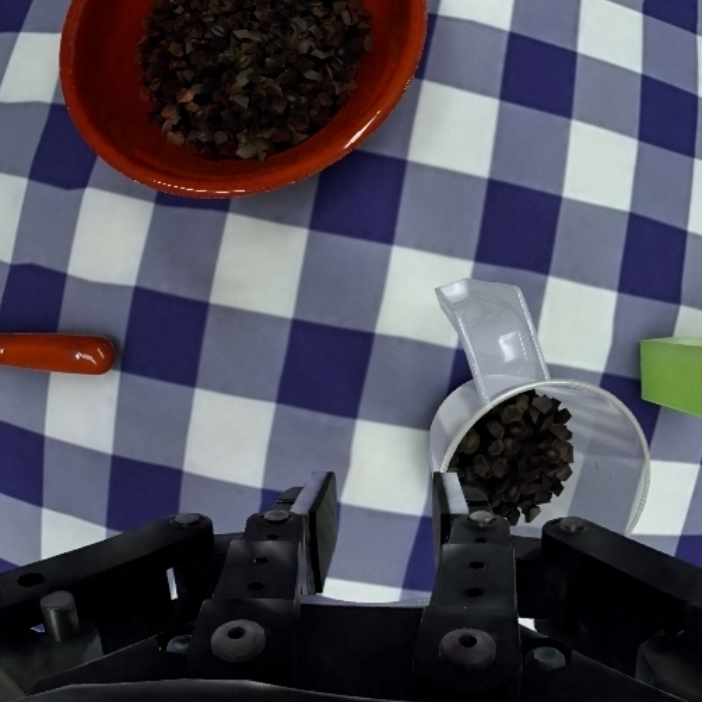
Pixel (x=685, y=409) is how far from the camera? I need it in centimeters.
22.3 centimeters

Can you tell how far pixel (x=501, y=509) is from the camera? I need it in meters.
0.236 meters

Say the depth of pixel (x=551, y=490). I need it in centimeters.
23.7 centimeters

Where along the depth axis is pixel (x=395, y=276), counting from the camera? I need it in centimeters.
26.3 centimeters

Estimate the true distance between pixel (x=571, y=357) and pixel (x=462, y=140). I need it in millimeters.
124 millimeters

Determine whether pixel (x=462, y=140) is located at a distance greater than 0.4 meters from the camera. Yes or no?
no

